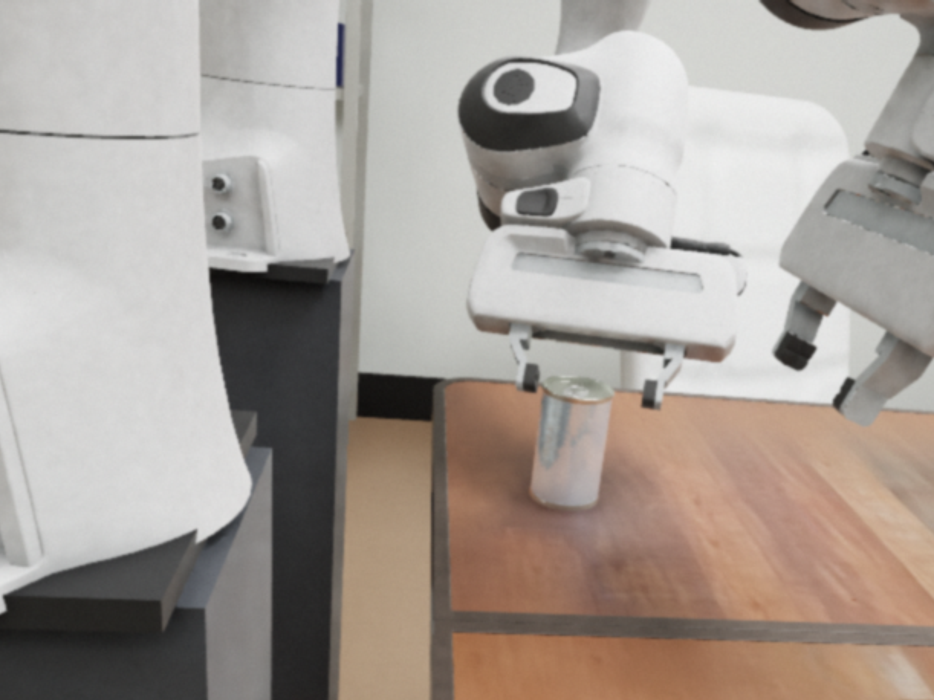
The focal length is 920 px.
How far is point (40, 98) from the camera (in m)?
0.266
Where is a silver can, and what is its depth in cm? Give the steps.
Position in the image: (564, 440)
Opposite edges: (563, 510), (579, 376)
Size in pixels = √((579 − 563)² + (510 − 376)²) = 135 px
Real size ≈ 10.3 cm
Distance from the camera = focal length × real size / size in pixels = 920 × 10.3 / 135 = 70.2 cm
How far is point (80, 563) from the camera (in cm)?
30.5
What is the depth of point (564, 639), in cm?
53.1
